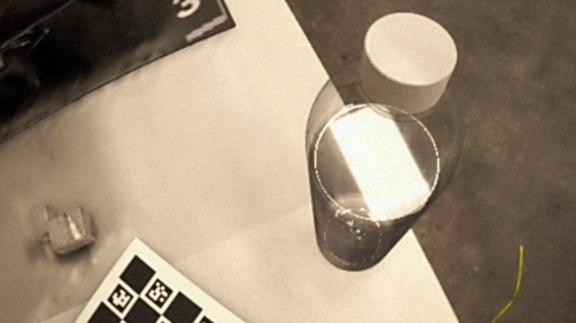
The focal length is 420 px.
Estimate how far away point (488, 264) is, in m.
1.256
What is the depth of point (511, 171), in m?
1.353
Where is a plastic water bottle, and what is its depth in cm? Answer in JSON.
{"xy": [419, 156], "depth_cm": 15.0}
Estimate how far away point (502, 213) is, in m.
1.306
